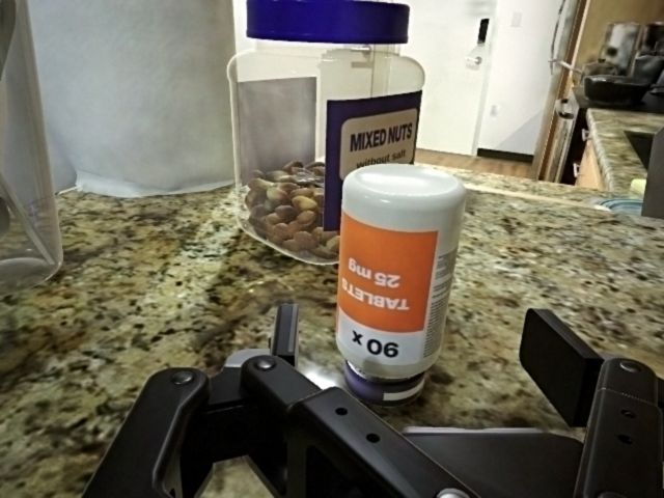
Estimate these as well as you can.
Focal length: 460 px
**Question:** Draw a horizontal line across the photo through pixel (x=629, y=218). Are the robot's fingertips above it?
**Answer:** no

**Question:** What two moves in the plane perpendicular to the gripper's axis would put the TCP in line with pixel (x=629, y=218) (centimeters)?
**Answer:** right 26.8 cm; down 2.5 cm

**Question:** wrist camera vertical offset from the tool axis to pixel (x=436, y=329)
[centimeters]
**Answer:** down 1.6 cm

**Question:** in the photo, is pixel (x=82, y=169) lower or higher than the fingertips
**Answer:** higher

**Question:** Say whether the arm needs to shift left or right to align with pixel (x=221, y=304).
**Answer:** left

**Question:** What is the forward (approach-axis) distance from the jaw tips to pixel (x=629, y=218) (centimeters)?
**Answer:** 27.6 cm

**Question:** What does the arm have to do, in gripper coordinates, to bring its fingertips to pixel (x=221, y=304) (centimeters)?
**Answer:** left 9.4 cm; down 4.2 cm; forward 11.5 cm

